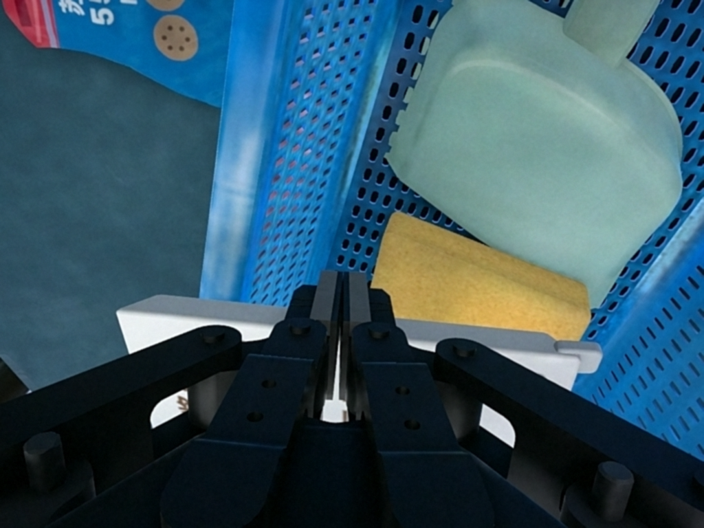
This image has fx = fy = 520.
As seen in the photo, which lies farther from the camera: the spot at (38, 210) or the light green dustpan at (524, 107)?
spot at (38, 210)
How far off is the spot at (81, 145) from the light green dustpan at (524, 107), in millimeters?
249
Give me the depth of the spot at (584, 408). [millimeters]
95
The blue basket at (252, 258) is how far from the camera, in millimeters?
215
